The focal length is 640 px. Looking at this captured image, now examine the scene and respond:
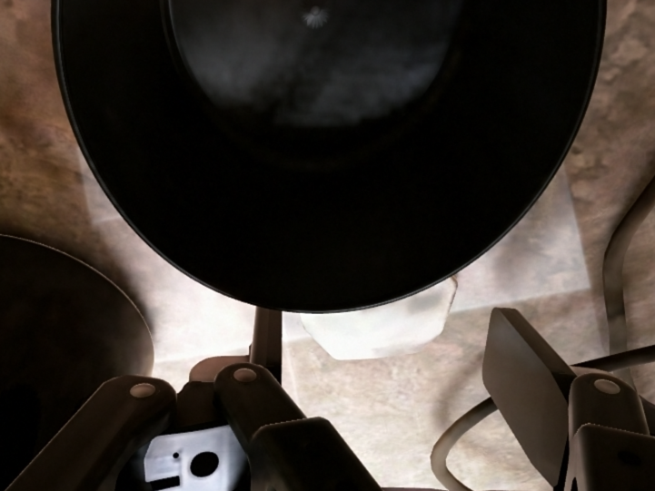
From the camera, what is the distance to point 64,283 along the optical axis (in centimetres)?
15.6

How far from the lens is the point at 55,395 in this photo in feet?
0.442

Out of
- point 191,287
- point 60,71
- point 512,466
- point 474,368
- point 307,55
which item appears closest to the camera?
point 60,71

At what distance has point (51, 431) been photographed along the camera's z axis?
0.129 m

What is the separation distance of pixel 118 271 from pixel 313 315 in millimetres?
55

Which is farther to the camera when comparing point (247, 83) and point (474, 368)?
point (474, 368)

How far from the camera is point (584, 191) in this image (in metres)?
0.163

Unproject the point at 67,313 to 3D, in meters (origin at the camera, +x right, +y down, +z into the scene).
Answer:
(-0.062, 0.016, 0.151)

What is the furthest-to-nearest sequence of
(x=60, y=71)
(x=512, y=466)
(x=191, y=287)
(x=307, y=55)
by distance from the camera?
1. (x=512, y=466)
2. (x=191, y=287)
3. (x=307, y=55)
4. (x=60, y=71)

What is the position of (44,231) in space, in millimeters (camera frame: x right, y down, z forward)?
(-73, -3, 162)

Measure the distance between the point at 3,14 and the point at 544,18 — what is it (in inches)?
4.09

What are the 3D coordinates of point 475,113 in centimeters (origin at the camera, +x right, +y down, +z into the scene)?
(2.9, -2.6, 12.9)

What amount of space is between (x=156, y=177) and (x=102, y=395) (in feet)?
0.134

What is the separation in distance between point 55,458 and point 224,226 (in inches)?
2.19

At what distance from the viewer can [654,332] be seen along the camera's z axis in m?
0.196

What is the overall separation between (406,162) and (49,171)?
85mm

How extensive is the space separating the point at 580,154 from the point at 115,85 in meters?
0.107

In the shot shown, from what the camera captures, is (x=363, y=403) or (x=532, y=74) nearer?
(x=532, y=74)

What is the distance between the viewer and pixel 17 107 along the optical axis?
139mm

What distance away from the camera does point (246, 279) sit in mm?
127

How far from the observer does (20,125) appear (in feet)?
0.467

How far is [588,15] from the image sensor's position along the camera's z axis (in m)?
0.095

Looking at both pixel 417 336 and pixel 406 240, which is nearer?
pixel 406 240
